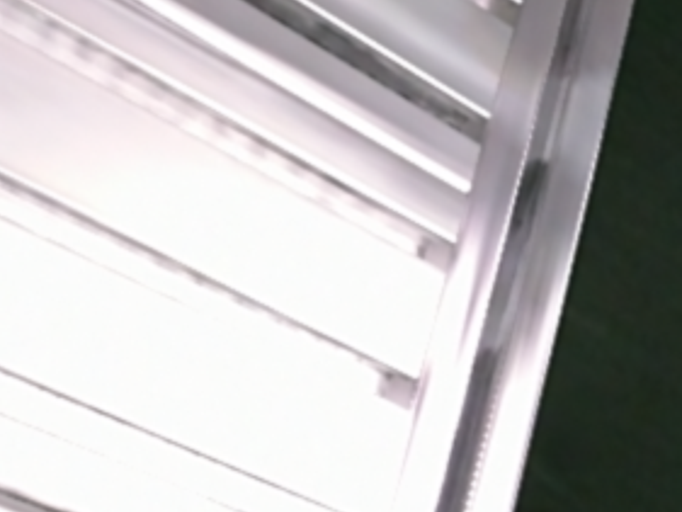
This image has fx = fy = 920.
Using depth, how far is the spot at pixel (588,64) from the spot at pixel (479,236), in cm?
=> 7.3 cm.
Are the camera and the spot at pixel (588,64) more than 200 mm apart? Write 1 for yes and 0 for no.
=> 1
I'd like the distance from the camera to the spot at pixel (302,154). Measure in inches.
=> 9.4 in.
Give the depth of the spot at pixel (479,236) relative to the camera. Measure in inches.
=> 10.4 in.
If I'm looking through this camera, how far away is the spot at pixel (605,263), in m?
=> 1.519 m.
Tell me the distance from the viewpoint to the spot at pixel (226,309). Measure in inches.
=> 9.1 in.
